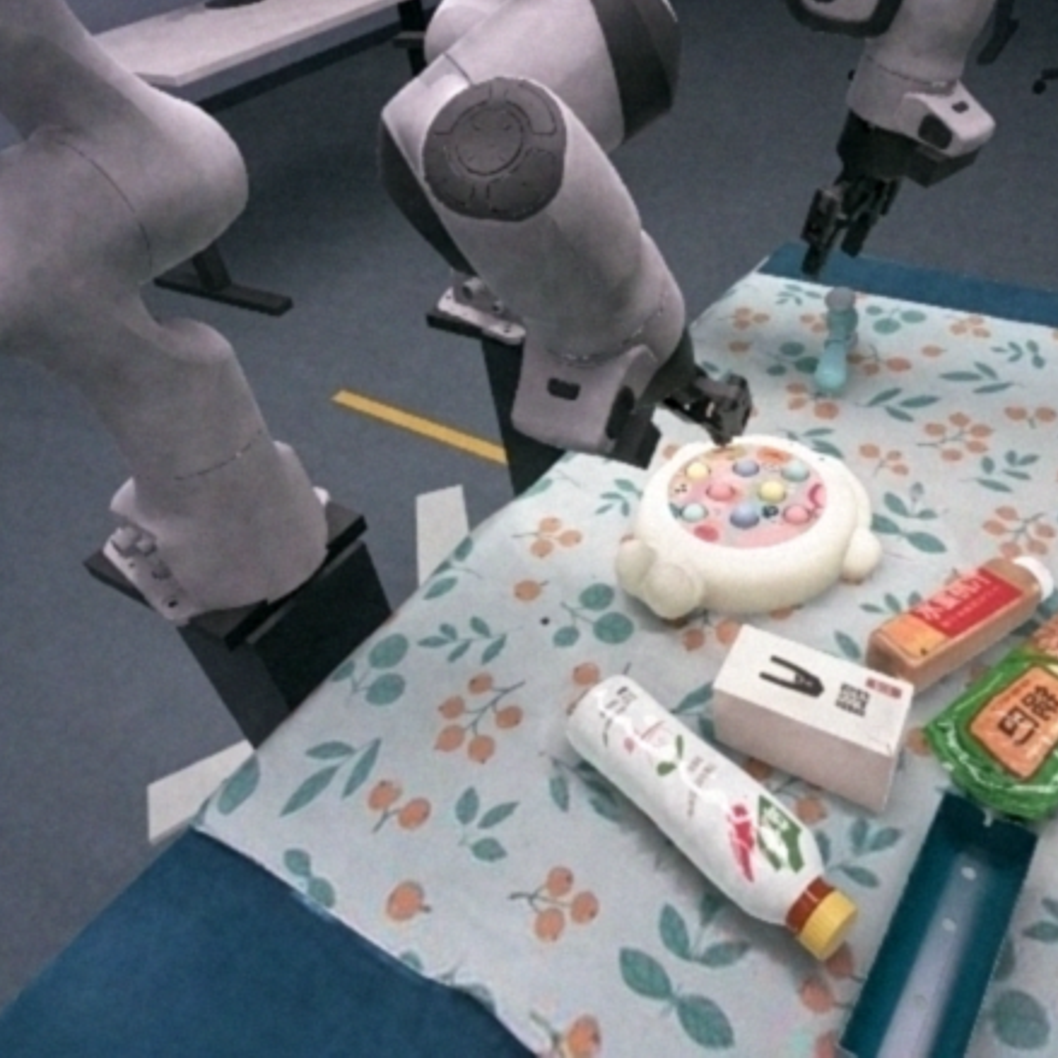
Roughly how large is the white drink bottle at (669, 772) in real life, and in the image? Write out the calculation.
True span ≈ 20.0 cm
Endpoints: (582, 694), (817, 905)
Apparent span = √((817 − 582)² + (905 − 694)²) = 316 px
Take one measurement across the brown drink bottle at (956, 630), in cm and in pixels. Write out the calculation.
True span ≈ 5.4 cm
Endpoints: (933, 595), (973, 656)
Apparent span = √((973 − 933)² + (656 − 595)²) = 73 px
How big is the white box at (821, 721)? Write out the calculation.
True span ≈ 12.9 cm
Endpoints: (713, 682), (901, 750)
Apparent span = √((901 − 713)² + (750 − 682)²) = 200 px
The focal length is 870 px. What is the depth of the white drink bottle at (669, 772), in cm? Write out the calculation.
Distance = focal length × true span ÷ apparent span = 870 × 20.0 ÷ 316 = 55.1 cm
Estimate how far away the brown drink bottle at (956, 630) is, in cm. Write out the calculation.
Distance = focal length × true span ÷ apparent span = 870 × 5.4 ÷ 73 = 64.4 cm
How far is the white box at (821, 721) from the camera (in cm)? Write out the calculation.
Distance = focal length × true span ÷ apparent span = 870 × 12.9 ÷ 200 = 56.1 cm
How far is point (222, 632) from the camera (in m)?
0.739
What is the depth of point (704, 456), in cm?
81.4
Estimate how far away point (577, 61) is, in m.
0.447
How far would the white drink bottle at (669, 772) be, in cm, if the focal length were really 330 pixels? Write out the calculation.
Distance = focal length × true span ÷ apparent span = 330 × 20.0 ÷ 316 = 20.9 cm
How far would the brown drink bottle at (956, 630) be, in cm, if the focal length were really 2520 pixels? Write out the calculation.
Distance = focal length × true span ÷ apparent span = 2520 × 5.4 ÷ 73 = 186.4 cm
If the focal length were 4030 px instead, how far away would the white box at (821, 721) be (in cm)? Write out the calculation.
Distance = focal length × true span ÷ apparent span = 4030 × 12.9 ÷ 200 = 259.9 cm
